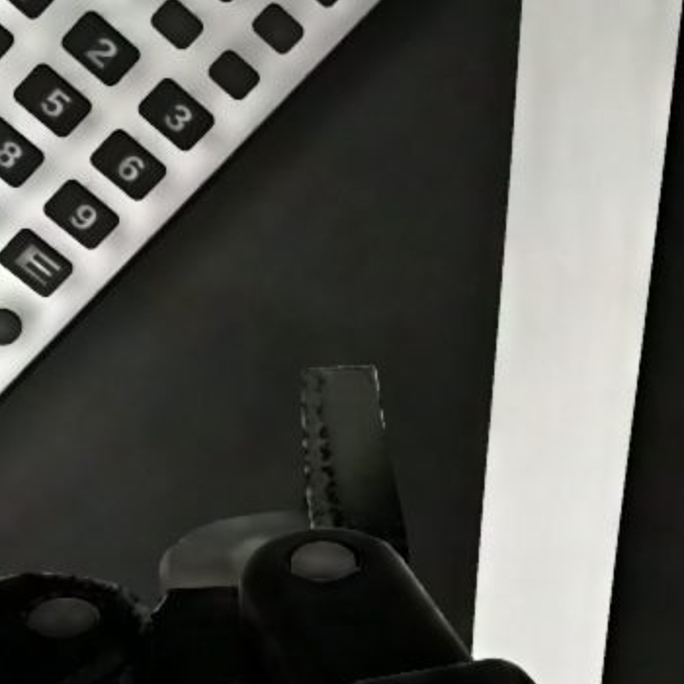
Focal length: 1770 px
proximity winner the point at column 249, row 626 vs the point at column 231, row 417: the point at column 249, row 626
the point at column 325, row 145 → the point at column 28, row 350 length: 5.5 cm
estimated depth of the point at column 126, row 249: 25.2 cm
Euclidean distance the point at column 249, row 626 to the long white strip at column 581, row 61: 15.7 cm
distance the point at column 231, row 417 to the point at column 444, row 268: 4.2 cm
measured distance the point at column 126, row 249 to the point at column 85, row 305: 1.1 cm
